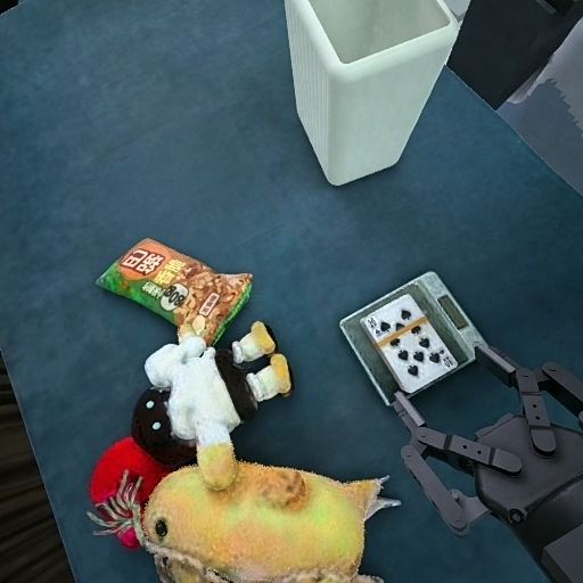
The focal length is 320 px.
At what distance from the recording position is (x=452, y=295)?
0.368 metres

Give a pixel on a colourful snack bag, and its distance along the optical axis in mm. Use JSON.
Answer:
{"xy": [200, 302], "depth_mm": 373}

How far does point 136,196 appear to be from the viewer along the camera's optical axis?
0.448m

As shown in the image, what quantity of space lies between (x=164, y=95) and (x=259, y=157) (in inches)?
7.62

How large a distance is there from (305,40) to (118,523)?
1.508 feet

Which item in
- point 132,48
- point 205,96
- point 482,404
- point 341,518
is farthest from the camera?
point 132,48

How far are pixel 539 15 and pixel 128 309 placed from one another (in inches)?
28.05

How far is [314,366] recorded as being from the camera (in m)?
0.365

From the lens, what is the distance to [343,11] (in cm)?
34.5

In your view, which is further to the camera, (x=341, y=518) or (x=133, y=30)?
(x=133, y=30)

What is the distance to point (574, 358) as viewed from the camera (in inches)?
13.32

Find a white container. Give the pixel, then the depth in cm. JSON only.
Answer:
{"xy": [370, 99], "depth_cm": 28.2}

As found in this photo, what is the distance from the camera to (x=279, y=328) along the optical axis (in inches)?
14.96

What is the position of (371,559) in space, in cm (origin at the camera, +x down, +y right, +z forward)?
(26.4, 7.9, 31.4)

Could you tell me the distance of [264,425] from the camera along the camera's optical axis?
35.5cm

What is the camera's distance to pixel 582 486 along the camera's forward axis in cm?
17.5

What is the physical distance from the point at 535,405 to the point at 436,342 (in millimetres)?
102

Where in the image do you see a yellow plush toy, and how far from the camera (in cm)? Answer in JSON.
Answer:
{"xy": [222, 524], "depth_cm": 26.2}

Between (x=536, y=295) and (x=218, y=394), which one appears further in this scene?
(x=536, y=295)

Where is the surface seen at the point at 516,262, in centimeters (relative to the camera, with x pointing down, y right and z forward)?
(-3.4, 26.0, 36.9)
